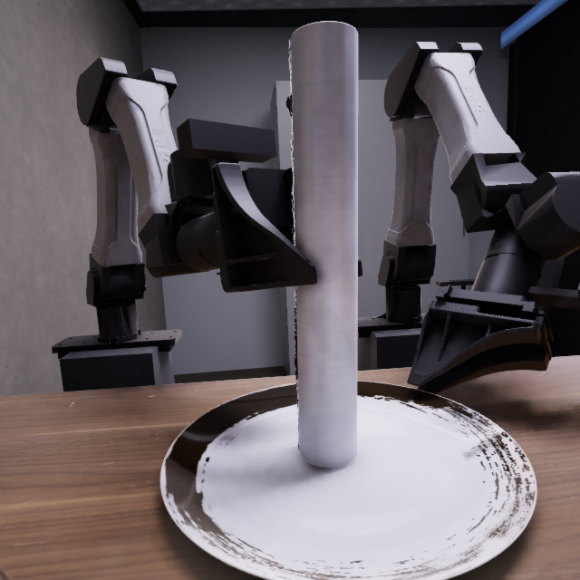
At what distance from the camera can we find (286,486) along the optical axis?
288mm

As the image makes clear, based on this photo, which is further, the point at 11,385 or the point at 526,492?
the point at 11,385

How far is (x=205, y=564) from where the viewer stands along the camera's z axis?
22.7 centimetres

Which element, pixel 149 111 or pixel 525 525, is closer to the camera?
pixel 525 525

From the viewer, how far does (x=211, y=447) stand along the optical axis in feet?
1.113

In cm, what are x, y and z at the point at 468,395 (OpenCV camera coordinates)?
(18.5, 11.0, 42.9)

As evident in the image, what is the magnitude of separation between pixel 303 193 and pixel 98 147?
0.423 metres

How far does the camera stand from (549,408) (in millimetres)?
392

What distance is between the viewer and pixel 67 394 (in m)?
0.484

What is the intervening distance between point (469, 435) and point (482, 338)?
0.290ft

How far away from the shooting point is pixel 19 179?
4.275ft

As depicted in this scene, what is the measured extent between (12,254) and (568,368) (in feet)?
4.618

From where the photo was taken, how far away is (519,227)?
0.399 metres

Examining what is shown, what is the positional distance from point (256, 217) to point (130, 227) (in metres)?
0.393

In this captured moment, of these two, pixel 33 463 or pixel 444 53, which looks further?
pixel 444 53

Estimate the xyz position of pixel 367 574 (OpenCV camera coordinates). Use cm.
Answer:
(3.9, 14.2, 20.5)

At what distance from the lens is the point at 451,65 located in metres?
0.527

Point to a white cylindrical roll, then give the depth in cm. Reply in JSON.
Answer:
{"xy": [336, 314], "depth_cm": 28.8}
